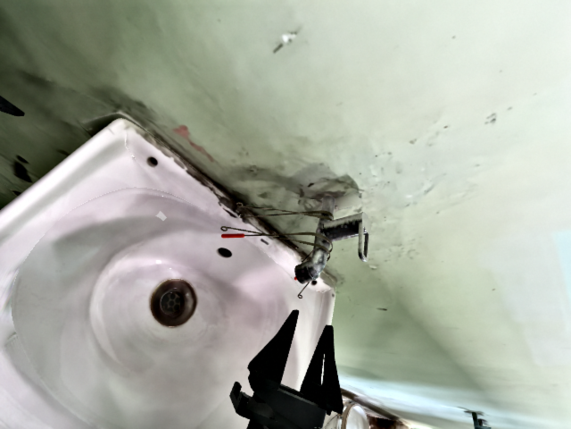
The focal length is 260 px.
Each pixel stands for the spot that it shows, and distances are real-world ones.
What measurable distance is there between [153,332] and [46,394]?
0.17 meters

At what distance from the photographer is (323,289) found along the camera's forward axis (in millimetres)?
482

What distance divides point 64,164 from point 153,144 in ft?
0.29

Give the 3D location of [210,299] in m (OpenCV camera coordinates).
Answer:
(-0.135, 0.153, 0.467)

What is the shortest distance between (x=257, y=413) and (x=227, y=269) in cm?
24.7

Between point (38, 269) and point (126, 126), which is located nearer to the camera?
point (38, 269)

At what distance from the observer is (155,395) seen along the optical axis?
12.21 inches

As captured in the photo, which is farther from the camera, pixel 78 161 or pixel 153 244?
pixel 153 244

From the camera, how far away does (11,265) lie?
221 mm

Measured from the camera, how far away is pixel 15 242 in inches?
8.75

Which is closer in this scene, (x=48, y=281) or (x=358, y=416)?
(x=48, y=281)

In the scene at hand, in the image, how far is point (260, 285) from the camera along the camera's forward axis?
0.45 meters

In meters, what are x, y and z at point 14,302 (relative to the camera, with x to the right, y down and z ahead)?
(-0.229, 0.074, 0.220)

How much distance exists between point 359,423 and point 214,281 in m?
1.61

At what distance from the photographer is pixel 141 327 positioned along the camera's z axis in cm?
38.2

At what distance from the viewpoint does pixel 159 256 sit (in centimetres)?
40.8

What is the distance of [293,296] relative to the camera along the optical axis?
447 millimetres
